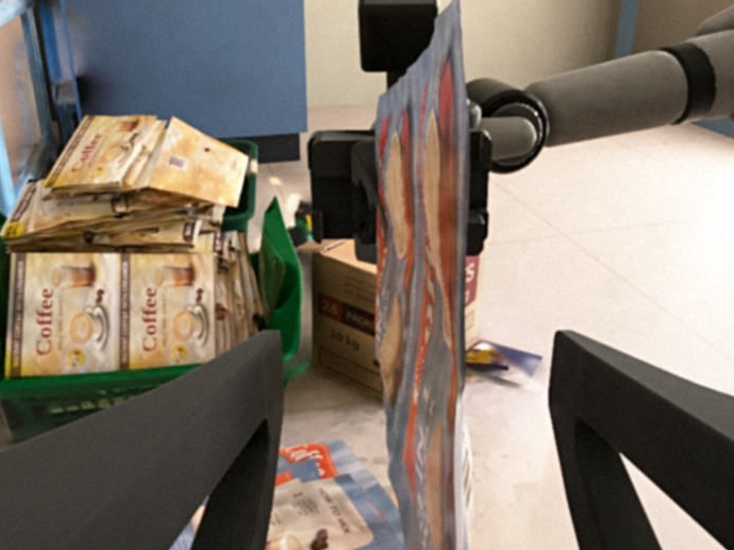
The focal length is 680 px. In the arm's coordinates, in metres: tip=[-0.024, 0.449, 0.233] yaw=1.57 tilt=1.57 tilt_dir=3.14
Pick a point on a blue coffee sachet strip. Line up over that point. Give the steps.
Blue coffee sachet strip: at (431, 521)
Going straight down, the gripper lands: below the picture
Error right in the picture ≈ 0.005 m
Error up in the picture ≈ 0.010 m
Picture right, in the arm's axes = (cos(yaw), sin(yaw)) = (cos(1.57), sin(1.57)) = (0.001, 1.000)
Picture up, in the arm's axes = (-sin(yaw), cos(yaw)) = (-1.000, 0.001)
Move = error right × picture right + error up × picture up = 0.005 × (0.001, 1.000) + 0.010 × (-1.000, 0.001) = (-0.010, 0.005) m
Target = tip + move = (-0.024, 0.449) + (-0.010, 0.005) = (-0.034, 0.454) m
Distance to move = √((-0.010)² + 0.005²) = 0.011 m
Lined up already (within 0.02 m)? 0.011 < 0.02, so yes
